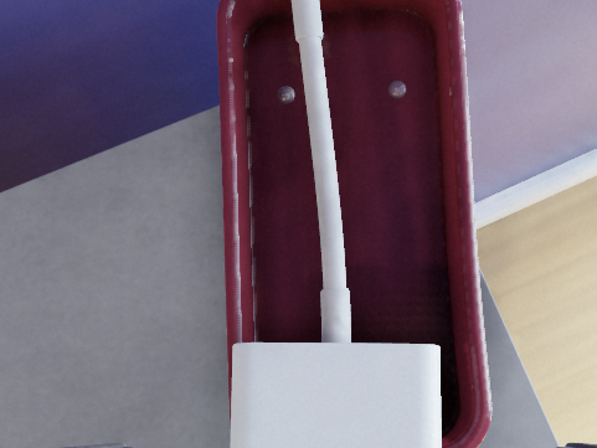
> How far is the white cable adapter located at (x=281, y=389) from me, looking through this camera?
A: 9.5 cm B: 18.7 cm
B
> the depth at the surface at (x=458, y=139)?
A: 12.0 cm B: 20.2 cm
B
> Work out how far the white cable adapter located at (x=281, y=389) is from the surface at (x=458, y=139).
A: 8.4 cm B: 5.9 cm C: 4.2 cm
B
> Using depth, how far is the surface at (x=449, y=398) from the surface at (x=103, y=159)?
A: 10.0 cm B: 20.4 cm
A
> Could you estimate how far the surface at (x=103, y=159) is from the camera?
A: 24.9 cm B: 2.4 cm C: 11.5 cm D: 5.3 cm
A
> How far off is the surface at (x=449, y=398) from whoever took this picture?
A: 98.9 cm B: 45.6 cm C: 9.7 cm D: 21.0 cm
D
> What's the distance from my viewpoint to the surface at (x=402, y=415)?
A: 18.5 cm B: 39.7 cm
A
